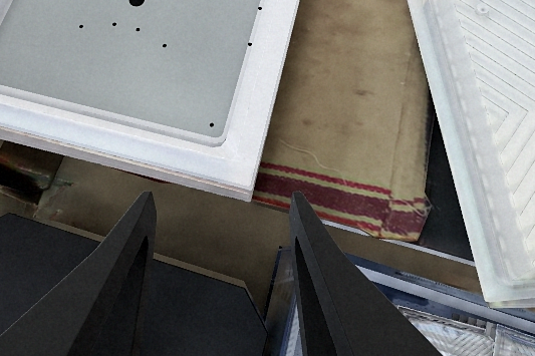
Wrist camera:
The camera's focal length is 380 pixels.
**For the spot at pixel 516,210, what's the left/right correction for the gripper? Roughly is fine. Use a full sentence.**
Measured sideways from the fingers, the position of the spot at pixel 516,210 is 15 cm to the right.

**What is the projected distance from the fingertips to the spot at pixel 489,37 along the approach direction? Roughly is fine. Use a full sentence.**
Moving straight along its axis, the tool tip reaches the level of the spot at pixel 489,37 after 13 cm.

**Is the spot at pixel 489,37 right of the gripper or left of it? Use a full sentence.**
With respect to the fingers, the spot at pixel 489,37 is located on the right.

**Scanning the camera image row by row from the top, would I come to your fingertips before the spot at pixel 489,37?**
No.

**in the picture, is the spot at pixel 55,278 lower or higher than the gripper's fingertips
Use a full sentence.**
The spot at pixel 55,278 is lower in the picture.

